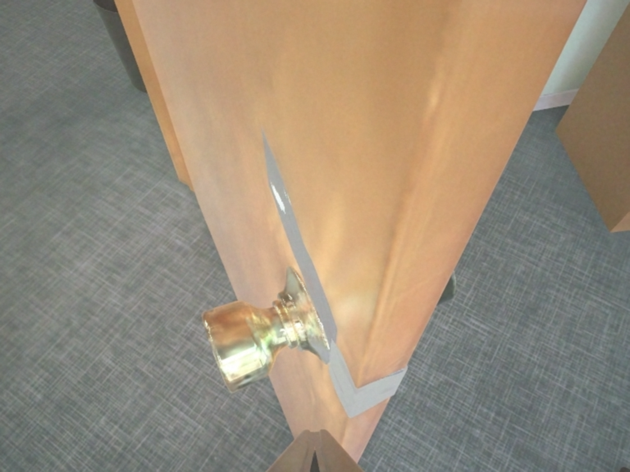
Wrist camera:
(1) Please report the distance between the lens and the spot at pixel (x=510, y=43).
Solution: 0.09 m
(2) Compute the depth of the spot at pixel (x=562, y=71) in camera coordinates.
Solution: 1.61 m
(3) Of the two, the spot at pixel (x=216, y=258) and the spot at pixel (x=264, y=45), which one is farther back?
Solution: the spot at pixel (x=216, y=258)
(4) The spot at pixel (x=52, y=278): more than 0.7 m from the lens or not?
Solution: yes
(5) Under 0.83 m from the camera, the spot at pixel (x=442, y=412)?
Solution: no
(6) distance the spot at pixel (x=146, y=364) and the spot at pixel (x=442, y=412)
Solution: 0.74 m
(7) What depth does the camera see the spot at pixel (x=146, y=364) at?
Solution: 1.24 m
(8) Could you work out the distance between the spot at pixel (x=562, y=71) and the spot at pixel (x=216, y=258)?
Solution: 1.26 m
